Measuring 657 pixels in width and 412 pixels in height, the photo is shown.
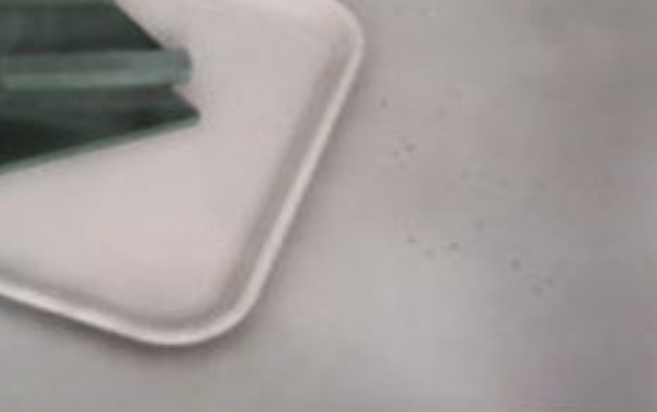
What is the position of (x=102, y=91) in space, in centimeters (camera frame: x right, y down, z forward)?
(-8.7, -4.4, 64.6)

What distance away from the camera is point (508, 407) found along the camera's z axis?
0.580 meters

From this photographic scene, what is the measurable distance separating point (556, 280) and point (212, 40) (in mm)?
173

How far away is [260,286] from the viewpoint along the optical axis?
0.587 meters

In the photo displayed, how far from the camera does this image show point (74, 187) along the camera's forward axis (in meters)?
0.618

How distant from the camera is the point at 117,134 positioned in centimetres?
63.2

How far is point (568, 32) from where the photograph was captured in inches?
28.13

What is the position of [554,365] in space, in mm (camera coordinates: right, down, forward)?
(80, 57, 595)

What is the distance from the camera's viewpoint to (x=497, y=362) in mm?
593

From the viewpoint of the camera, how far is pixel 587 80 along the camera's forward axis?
696 mm

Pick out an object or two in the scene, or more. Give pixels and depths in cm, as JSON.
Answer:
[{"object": "white tray", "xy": [277, 80], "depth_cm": 66.9}]

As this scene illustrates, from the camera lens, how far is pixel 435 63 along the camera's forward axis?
0.692 m
